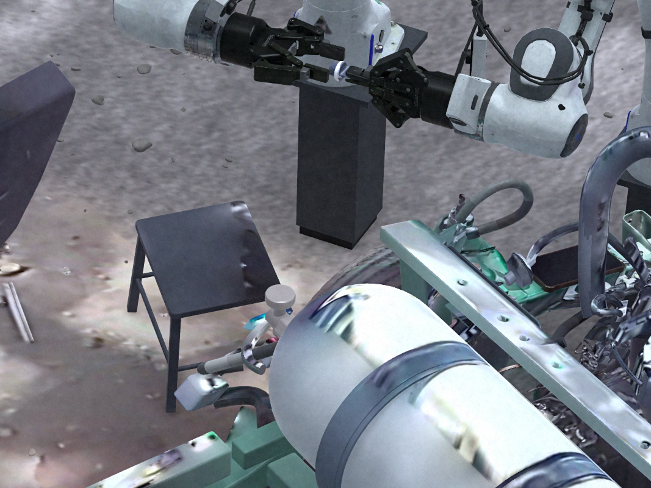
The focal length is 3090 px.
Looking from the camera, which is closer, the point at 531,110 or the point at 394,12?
the point at 531,110

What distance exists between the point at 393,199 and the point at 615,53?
0.645 meters

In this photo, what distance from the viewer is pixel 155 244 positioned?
506.2cm

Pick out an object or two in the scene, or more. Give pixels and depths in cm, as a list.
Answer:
- stool (216, 276): 500.0 cm
- hose (520, 215): 446.9 cm
- tube (232, 364): 448.3 cm

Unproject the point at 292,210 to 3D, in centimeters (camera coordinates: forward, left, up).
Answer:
(548.3, 5.8, 5.9)

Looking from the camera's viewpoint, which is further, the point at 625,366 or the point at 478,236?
the point at 478,236

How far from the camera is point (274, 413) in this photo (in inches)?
168.61

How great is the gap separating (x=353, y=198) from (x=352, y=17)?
383mm

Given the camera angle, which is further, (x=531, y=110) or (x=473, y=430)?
(x=531, y=110)

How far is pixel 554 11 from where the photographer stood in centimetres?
600.8

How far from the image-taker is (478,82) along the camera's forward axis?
4363 mm

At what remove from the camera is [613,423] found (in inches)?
160.83

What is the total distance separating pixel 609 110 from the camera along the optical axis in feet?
18.868

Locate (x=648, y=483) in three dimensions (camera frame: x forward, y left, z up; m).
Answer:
(4.365, -0.456, -0.338)

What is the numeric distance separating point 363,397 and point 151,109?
1.713 m

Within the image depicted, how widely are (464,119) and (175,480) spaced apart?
650 mm

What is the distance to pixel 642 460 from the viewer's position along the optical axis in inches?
158.75

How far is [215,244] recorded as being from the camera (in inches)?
199.36
